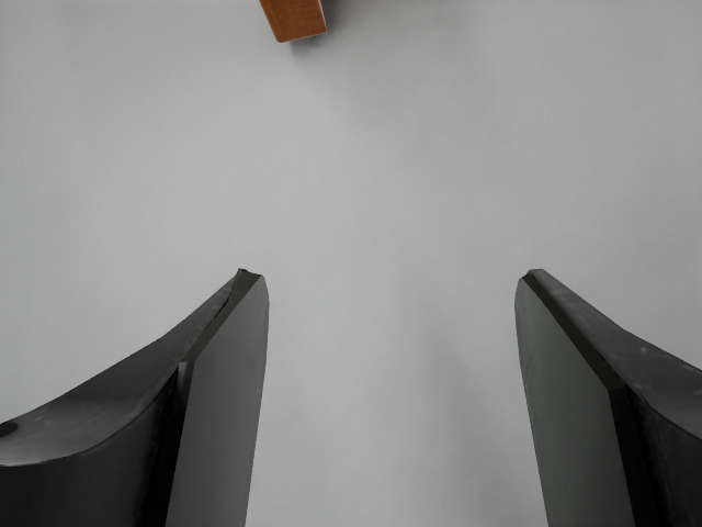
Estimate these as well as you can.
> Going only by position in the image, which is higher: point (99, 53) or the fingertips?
In the image, point (99, 53) appears higher than the fingertips.
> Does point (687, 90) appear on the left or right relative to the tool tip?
Point (687, 90)? right.
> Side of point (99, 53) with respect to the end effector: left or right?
Left, no doubt.
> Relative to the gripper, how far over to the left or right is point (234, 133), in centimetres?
Should be 6.2 cm to the left.
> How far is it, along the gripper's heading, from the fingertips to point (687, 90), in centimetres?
9.4 cm along the approach axis.
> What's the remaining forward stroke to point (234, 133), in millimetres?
153 mm.
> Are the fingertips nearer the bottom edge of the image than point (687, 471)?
No.
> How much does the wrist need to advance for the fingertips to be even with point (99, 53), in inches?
That'd be 8.8 in.
